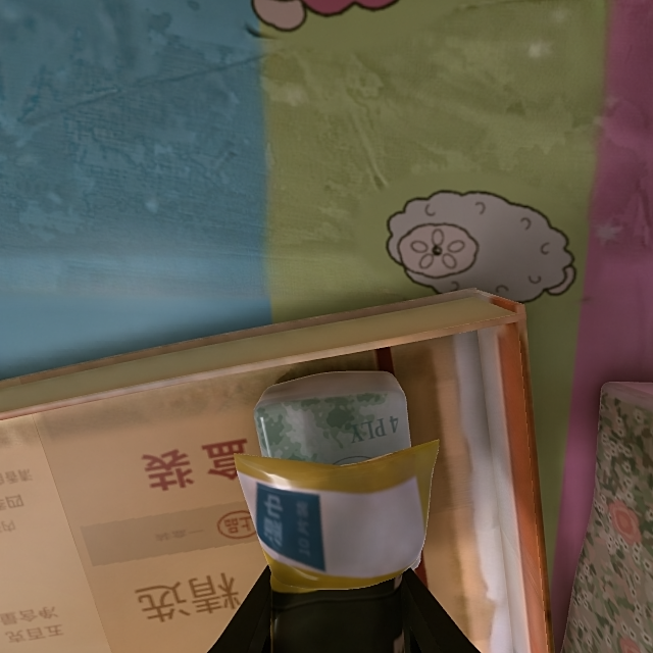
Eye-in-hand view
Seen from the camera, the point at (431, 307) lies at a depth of 0.126 metres.
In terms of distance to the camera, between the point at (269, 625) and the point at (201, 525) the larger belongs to the point at (201, 525).
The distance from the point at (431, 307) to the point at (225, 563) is 0.154 metres.
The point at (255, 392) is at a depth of 0.135 metres.
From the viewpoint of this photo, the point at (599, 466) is 0.140 metres away.
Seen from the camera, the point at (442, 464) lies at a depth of 0.142 metres.
